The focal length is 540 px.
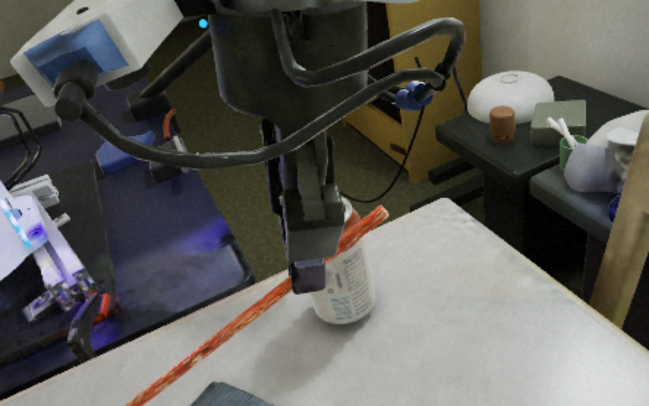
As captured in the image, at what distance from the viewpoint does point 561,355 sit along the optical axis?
1.525ft

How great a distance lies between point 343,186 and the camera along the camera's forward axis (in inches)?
83.98

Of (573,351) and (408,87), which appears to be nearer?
(408,87)

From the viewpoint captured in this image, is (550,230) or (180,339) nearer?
(180,339)

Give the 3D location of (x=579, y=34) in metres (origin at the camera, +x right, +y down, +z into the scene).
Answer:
(0.700, -0.463, 1.481)

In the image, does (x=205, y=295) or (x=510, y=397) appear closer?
(x=510, y=397)

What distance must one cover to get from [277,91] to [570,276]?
1491 millimetres

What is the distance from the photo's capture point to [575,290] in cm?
147.6

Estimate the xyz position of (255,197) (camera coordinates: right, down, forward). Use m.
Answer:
(-0.279, -0.023, 2.202)

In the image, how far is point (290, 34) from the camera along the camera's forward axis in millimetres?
238

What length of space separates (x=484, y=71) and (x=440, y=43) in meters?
0.246

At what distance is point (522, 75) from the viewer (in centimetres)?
144.0

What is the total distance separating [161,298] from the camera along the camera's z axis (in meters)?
0.668

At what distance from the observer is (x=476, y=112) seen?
1436mm

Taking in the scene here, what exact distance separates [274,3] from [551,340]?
395mm

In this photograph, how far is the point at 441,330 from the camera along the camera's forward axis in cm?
51.3

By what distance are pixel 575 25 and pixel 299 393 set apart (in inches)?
54.74
